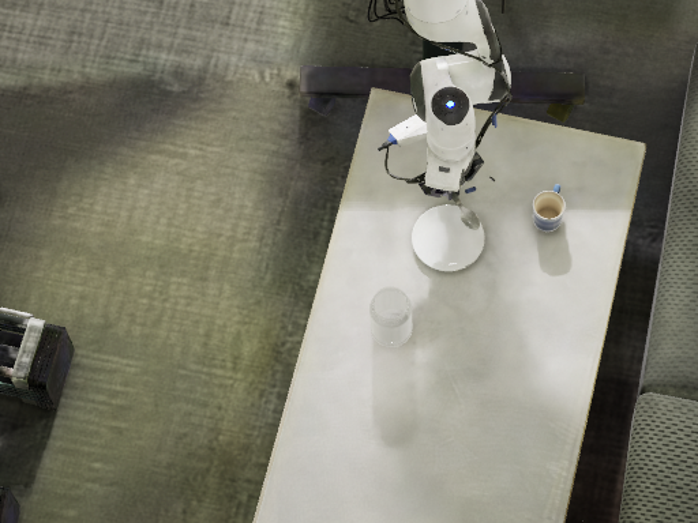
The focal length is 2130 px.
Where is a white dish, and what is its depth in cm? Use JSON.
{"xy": [434, 241], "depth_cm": 411.4}
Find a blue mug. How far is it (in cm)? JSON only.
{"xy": [547, 217], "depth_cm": 412.1}
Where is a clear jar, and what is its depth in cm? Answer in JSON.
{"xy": [383, 309], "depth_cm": 405.2}
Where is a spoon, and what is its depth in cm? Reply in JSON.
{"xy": [473, 224], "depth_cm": 406.9}
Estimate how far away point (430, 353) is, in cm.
403.1
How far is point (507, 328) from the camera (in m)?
4.045
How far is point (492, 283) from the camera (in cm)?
408.2
